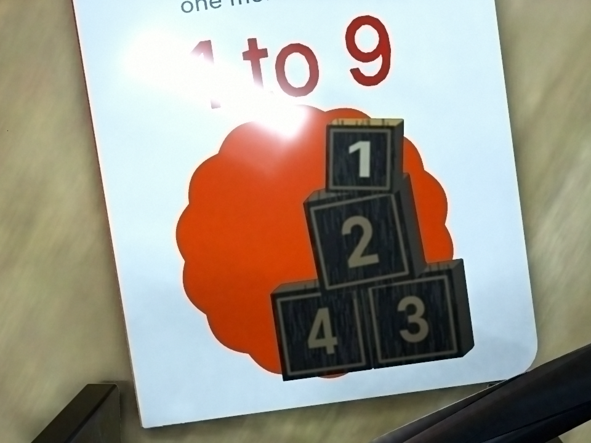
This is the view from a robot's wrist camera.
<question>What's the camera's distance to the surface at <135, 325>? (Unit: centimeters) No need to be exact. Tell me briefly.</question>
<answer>It's roughly 13 centimetres from the lens.</answer>
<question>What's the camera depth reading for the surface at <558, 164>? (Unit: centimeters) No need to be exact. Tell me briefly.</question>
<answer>Roughly 14 centimetres from the viewpoint.</answer>
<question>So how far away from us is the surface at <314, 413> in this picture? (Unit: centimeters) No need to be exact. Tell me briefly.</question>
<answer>It's 15 centimetres away.</answer>
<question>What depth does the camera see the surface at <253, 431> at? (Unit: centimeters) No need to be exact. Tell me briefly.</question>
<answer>It's about 15 centimetres away.</answer>
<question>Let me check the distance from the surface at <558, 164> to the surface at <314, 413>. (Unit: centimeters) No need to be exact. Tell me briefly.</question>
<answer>Around 8 centimetres, point to point.</answer>
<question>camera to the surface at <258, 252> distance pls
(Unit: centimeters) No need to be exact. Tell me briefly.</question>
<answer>I'd say 13 centimetres.</answer>
